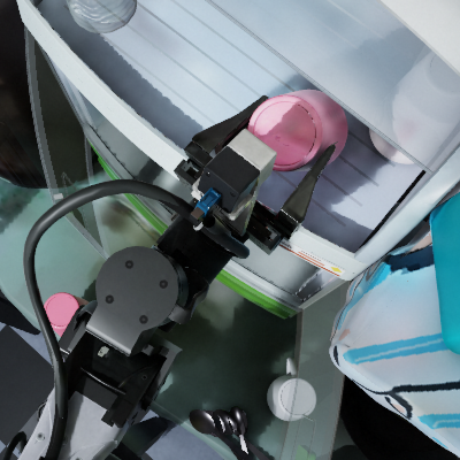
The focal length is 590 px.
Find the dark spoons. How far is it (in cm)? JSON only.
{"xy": [216, 421], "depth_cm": 107.7}
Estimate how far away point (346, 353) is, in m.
0.46
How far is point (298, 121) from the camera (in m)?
0.46
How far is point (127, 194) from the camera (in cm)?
111.6
